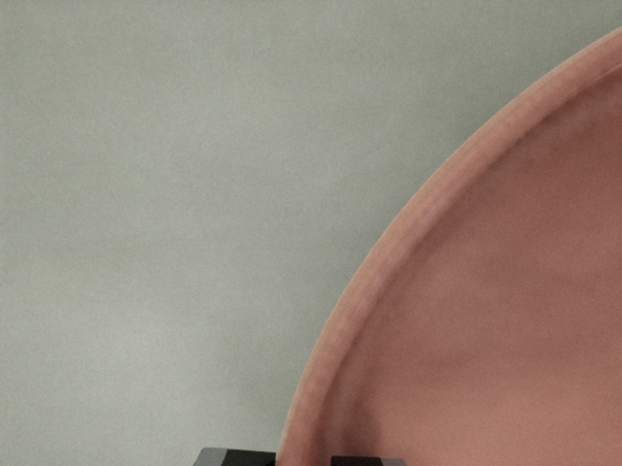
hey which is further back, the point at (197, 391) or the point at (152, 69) The point at (197, 391)
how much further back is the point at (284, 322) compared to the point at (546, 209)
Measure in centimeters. 6.0 cm
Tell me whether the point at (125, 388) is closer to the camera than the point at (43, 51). No
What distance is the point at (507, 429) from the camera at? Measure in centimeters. 9.1 cm
